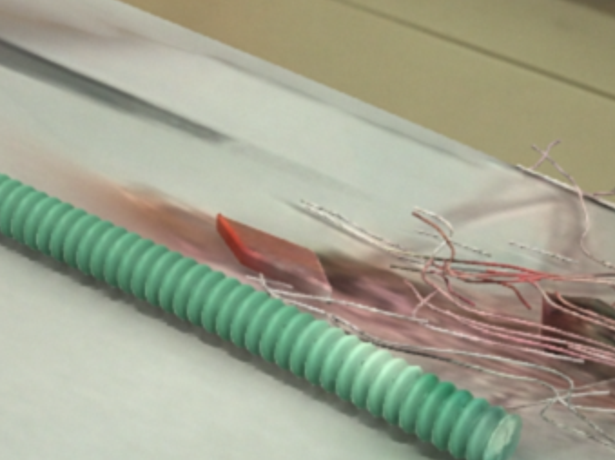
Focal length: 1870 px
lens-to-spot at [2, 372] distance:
694 millimeters
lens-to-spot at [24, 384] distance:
688 millimeters
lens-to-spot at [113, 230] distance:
736 millimeters
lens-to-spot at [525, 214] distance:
807 millimeters
